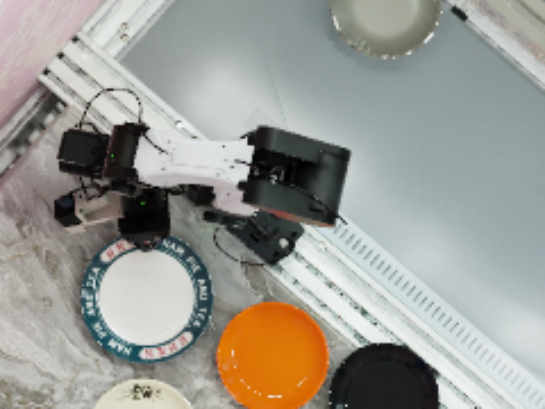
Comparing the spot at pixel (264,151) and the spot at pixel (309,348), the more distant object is the spot at pixel (309,348).
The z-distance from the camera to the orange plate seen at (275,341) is 2.25 meters.
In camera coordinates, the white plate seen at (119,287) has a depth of 2.24 meters.
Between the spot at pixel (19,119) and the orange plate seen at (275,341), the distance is 0.47 meters.
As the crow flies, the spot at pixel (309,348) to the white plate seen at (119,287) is 0.27 meters.
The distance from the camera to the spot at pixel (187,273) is 2.24 meters.
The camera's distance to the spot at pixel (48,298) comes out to 2.24 meters.
